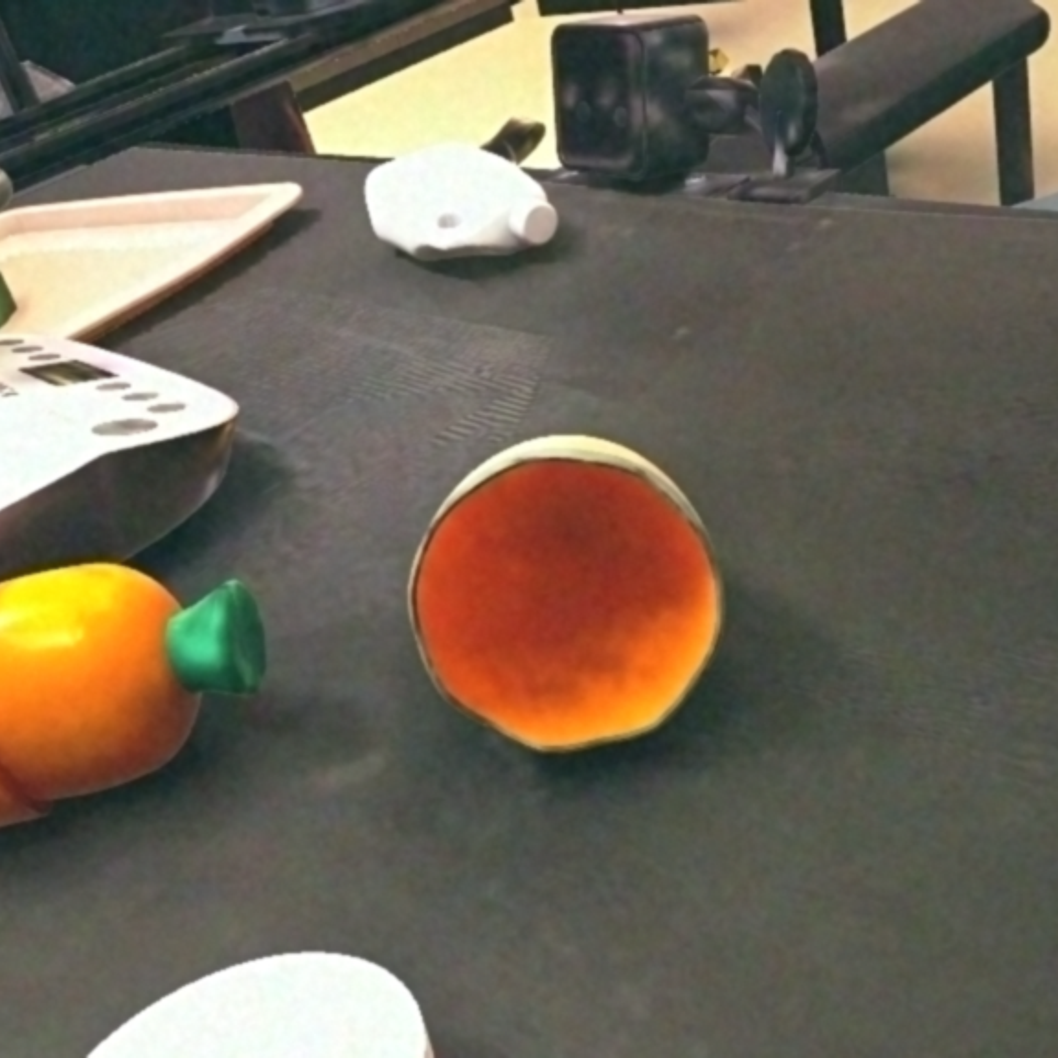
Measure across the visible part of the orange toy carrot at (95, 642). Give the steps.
Physical span ≈ 3.5 cm
Edges: (70, 567), (140, 776)
Span in pixels = √((140 - 70)² + (776 - 567)²) = 220 px
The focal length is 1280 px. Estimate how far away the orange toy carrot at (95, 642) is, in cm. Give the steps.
Depth = focal length × physical span / span in pixels = 1280 × 3.5 / 220 = 20.4 cm
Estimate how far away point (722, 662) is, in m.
0.197
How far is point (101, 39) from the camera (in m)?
0.939
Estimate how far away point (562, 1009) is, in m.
0.151
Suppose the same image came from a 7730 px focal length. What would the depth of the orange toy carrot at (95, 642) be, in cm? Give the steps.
Depth = focal length × physical span / span in pixels = 7730 × 3.5 / 220 = 123.0 cm
